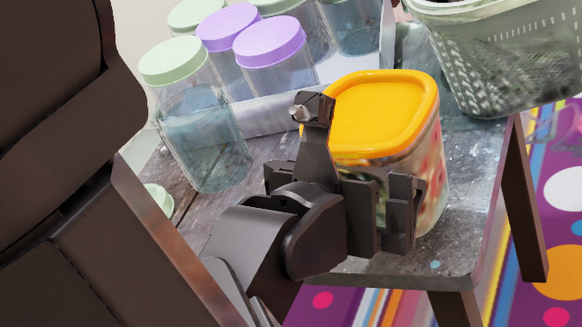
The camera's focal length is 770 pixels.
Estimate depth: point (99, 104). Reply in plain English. The depth is 27.6 cm.
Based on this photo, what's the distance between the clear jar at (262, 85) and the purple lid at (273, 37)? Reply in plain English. It comes to 6.3 cm.
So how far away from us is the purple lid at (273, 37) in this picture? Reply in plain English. The purple lid at (273, 37) sits about 98.5 cm away.
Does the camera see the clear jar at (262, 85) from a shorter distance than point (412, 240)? no
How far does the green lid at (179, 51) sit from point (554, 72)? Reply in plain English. roughly 47.7 cm
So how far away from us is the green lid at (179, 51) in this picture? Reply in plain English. Estimated at 103.3 cm.
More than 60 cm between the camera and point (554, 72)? yes
